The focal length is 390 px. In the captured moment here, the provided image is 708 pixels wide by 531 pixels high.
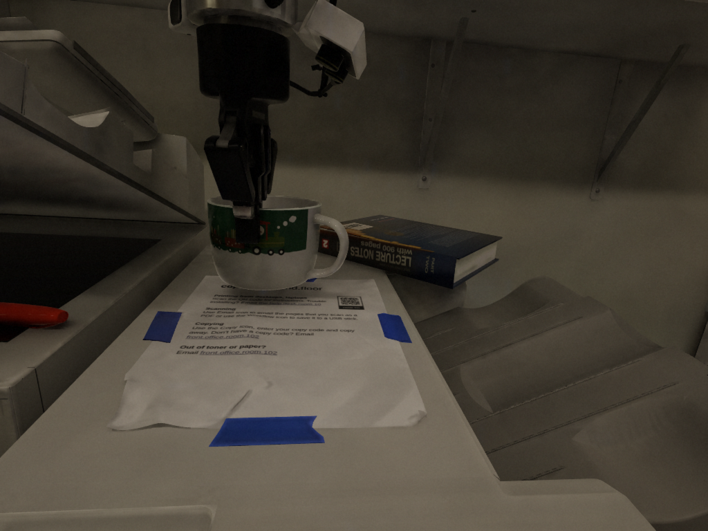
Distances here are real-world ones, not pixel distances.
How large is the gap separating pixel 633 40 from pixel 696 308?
2.407 feet

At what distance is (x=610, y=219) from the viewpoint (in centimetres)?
93.2

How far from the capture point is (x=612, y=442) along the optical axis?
328mm

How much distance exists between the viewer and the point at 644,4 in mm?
541

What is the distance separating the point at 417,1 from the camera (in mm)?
588

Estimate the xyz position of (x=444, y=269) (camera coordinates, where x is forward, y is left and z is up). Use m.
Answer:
(0.510, -0.117, -0.006)

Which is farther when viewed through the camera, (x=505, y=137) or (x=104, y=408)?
(x=505, y=137)

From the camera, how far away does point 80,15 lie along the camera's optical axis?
27.88 inches

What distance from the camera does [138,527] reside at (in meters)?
0.190

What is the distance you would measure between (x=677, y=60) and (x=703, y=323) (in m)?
0.713

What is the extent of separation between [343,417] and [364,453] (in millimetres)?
33

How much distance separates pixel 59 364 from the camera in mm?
292

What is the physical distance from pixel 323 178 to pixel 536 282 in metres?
0.471

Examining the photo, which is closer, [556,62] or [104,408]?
[104,408]

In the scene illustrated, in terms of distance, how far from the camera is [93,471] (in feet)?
0.683

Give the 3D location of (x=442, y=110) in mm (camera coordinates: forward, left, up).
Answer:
(752, -170, 297)

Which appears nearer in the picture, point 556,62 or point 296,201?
point 296,201
